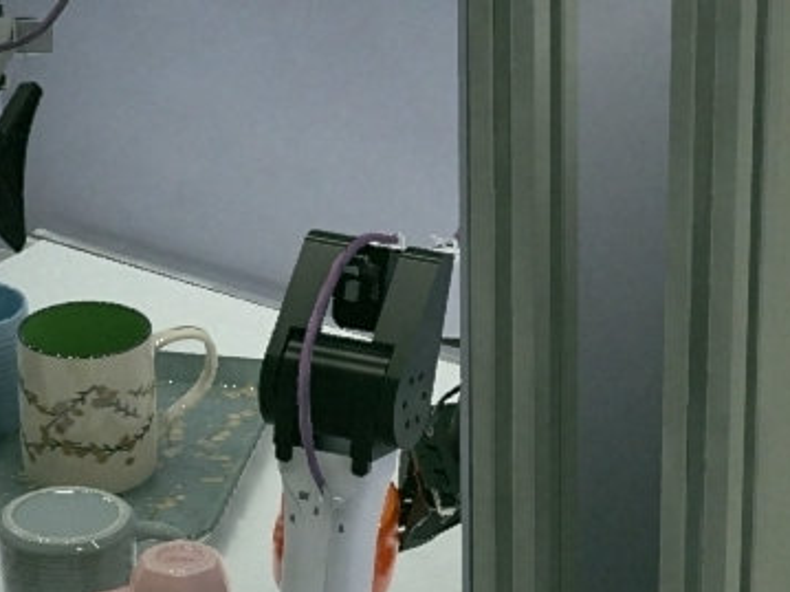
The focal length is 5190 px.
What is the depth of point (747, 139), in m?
2.447
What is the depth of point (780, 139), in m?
2.475
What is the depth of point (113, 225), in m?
4.266
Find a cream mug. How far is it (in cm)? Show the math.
Position in the image: (78, 406)
Opposite edges: (117, 303), (117, 492)
Apparent size = 492 - 303 = 189 px
Actual size ~ 14.3 cm
Depth = focal length * actual size / apparent size = 5190 * 14.3 / 189 = 392.7 cm
